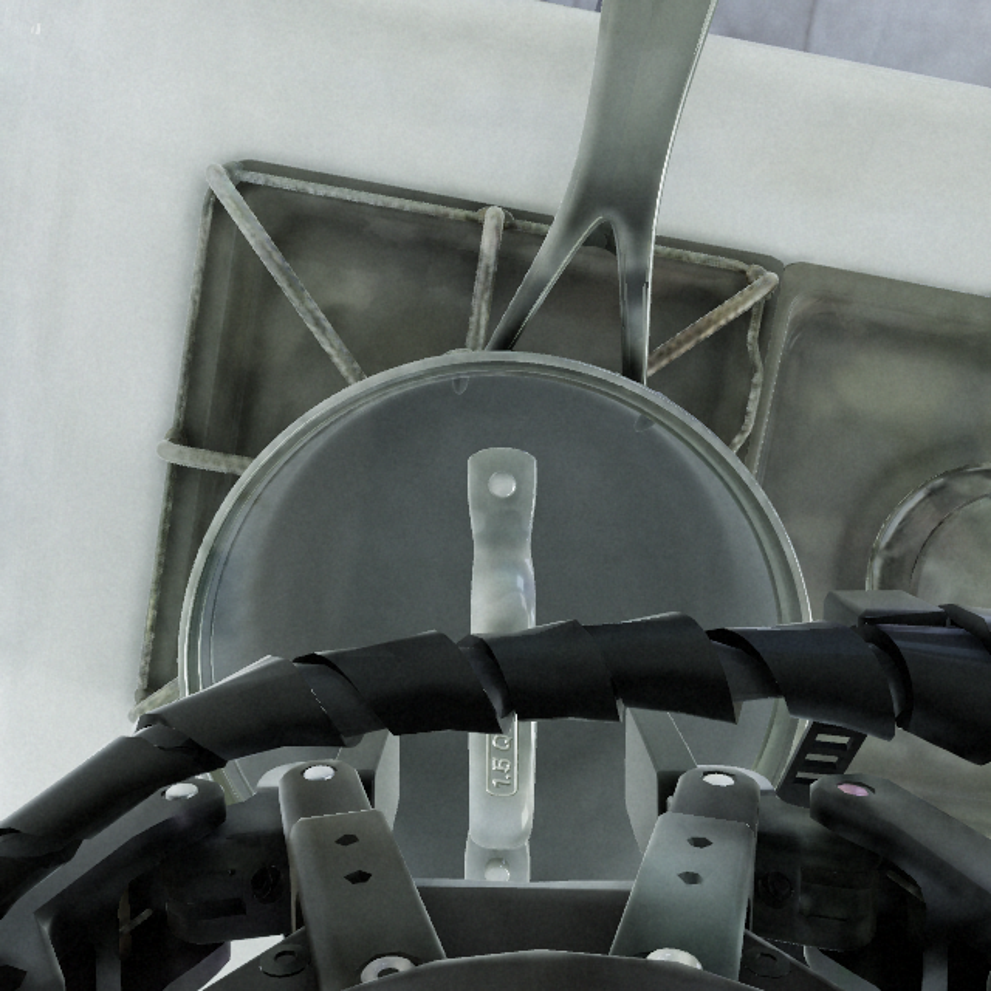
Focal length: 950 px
**How much reach is still needed along the approach axis to get level with the black saucepan located at x=644, y=98? In inches, please.**
1.9 inches

**How much reach is still needed along the approach axis to get level with the grate located at x=477, y=325? In inches, please.**
6.0 inches

**How much reach is still needed along the approach axis to get level with point x=330, y=234? In inches, please.**
8.1 inches

